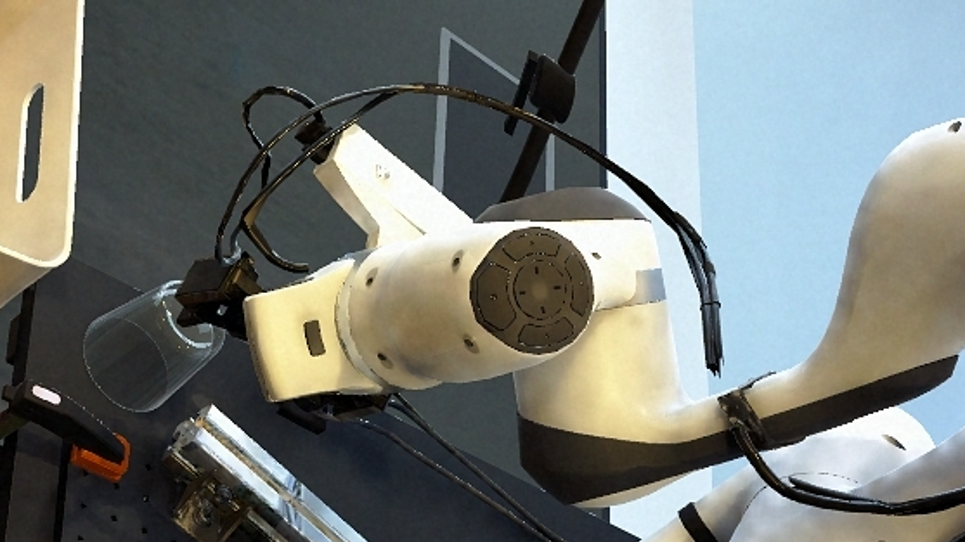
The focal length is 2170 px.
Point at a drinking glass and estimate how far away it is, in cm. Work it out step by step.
Location: (139, 354)
Opposite edges: (116, 308), (183, 383)
Size in pixels = √((183 − 116)² + (383 − 308)²) = 101 px
Real size ≈ 7.1 cm
Distance = focal length × real size ÷ size in pixels = 2170 × 7.1 ÷ 101 = 152.5 cm
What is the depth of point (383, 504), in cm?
168.7
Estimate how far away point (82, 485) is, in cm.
146.6
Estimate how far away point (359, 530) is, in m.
1.656
